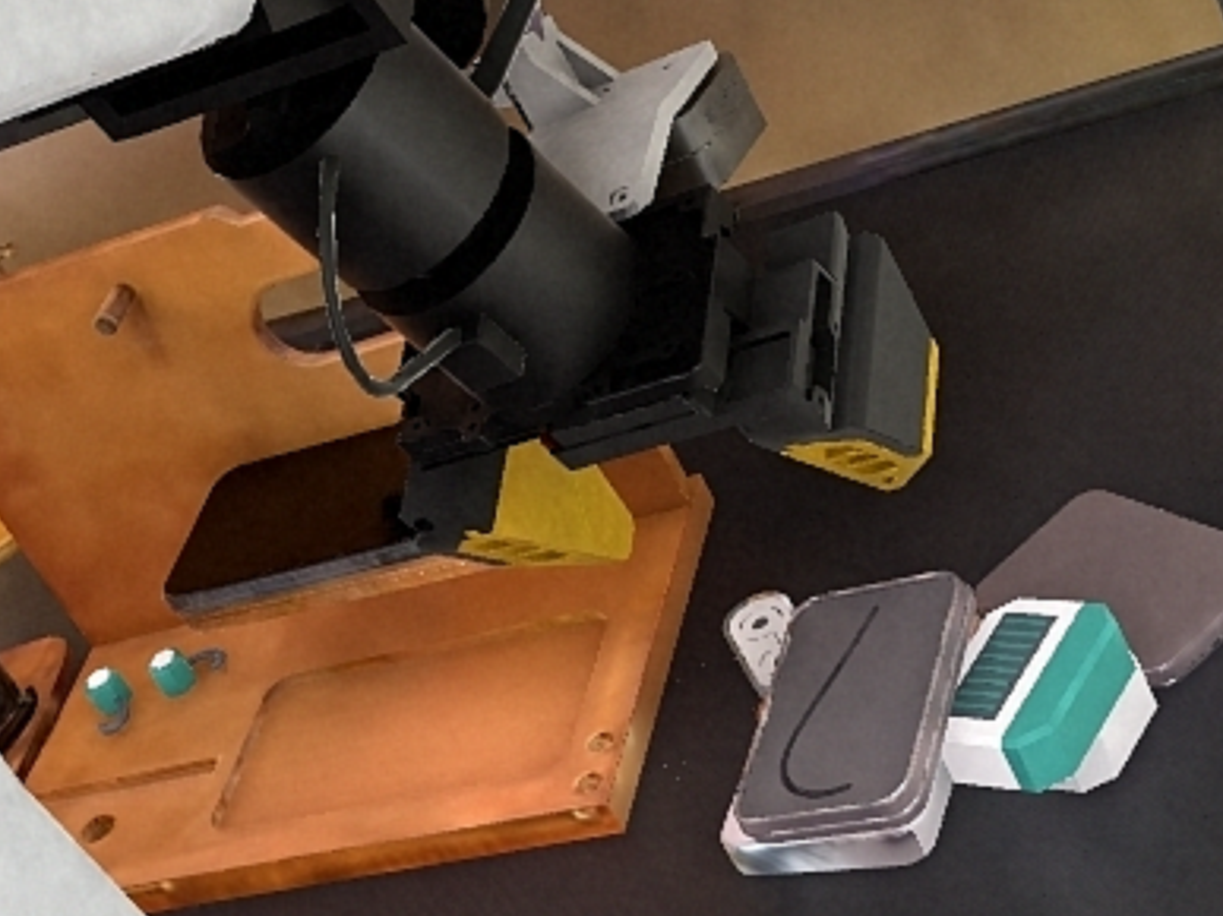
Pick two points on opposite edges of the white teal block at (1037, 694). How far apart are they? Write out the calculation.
Real size ≈ 4.3 cm
Opposite edges: (961, 676), (1111, 712)
Size in the image = sqrt((1111 - 961)^2 + (712 - 676)^2) = 154 px
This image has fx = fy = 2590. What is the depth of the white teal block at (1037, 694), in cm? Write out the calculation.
Distance from the camera = focal length * real size / size in the image = 2590 * 4.3 / 154 = 72.3 cm
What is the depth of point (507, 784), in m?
0.866
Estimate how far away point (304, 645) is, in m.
0.994
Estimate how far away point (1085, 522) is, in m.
0.837
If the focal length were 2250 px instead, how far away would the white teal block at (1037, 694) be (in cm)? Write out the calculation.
Distance from the camera = focal length * real size / size in the image = 2250 * 4.3 / 154 = 62.8 cm
